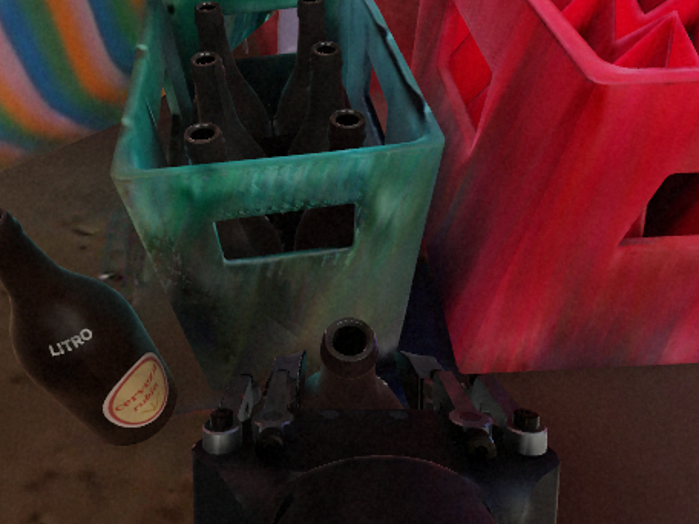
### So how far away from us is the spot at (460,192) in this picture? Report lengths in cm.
47.8

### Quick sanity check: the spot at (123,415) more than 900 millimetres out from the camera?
No.

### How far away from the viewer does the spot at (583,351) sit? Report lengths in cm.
49.7

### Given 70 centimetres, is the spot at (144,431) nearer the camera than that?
Yes.

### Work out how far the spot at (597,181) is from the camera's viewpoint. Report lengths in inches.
12.2

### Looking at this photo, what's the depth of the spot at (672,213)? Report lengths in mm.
485

